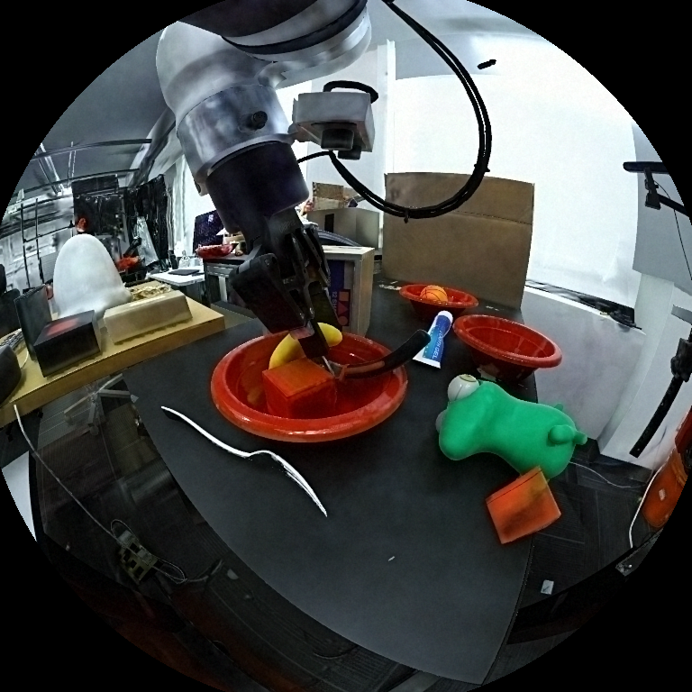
measured distance the empty red bowl seen at 514,341 to the orange-red block seen at 531,500:
31.9 cm
the orange-red block seen at 531,500 range from camera:
11.0 cm
camera proximity the silver utensil seen at 268,460 vs the tan small box seen at 114,319:
the silver utensil
direct distance the tan small box seen at 114,319–point 453,369:
52.8 cm
sensor-to-empty red bowl seen at 514,341 distance:
36.1 cm
